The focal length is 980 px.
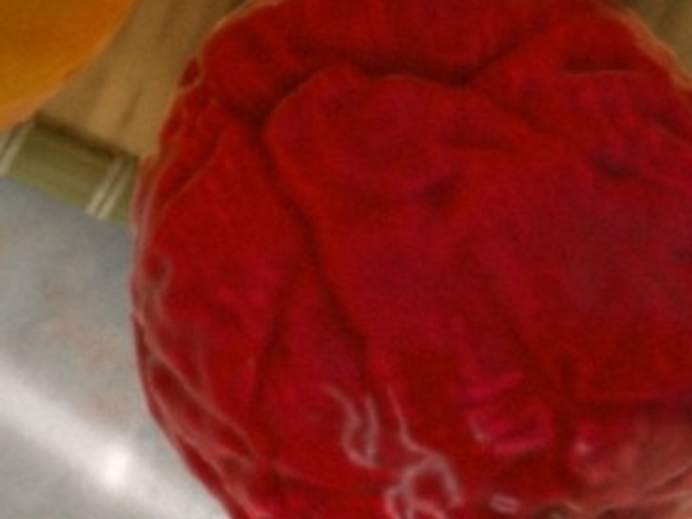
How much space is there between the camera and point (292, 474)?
80 millimetres

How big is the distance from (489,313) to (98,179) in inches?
2.81

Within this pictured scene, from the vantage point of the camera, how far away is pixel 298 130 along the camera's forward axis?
81 mm

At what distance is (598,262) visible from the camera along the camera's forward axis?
7.2cm

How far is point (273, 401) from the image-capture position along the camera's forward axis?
78mm

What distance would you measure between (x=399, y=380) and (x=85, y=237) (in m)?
0.09

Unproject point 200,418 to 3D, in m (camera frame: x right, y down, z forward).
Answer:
(-0.013, 0.014, 0.088)

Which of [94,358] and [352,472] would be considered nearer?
[352,472]

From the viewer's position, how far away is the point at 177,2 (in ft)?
0.41

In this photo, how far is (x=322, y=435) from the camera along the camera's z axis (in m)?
0.08

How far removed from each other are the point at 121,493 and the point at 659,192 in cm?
11.6

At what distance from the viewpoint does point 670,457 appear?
7.4 cm

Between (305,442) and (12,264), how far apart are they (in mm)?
84

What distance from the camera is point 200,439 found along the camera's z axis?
3.54 inches

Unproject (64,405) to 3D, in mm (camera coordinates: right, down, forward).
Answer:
(-44, 23, 156)

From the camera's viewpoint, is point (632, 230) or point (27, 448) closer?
point (632, 230)
